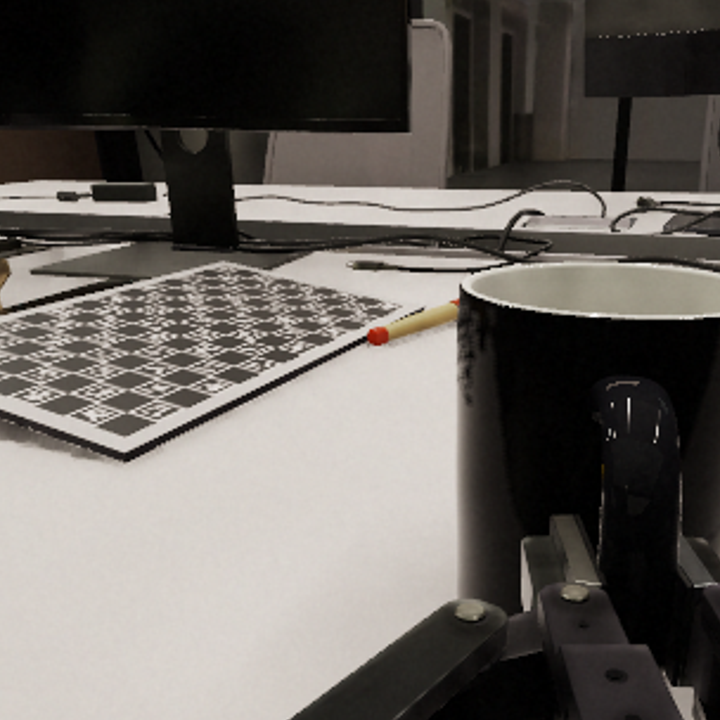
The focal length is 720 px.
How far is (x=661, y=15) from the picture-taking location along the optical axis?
996mm

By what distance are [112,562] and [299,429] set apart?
0.125 m

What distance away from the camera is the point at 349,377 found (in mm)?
437

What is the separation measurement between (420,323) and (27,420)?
256 mm

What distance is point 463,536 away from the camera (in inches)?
7.86

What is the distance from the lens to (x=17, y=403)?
0.379 metres

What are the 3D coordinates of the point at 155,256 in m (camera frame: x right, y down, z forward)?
(-0.214, -0.103, 0.836)

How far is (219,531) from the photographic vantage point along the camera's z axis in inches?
10.78

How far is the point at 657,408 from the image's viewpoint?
132 millimetres

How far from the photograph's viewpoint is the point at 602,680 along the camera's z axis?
0.276ft

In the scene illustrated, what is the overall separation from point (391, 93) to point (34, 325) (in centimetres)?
32.4

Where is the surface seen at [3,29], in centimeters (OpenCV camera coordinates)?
(-34.5, -31.9, 82.0)

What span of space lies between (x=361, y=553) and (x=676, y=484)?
0.483 feet

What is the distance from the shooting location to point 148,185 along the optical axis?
4.856ft
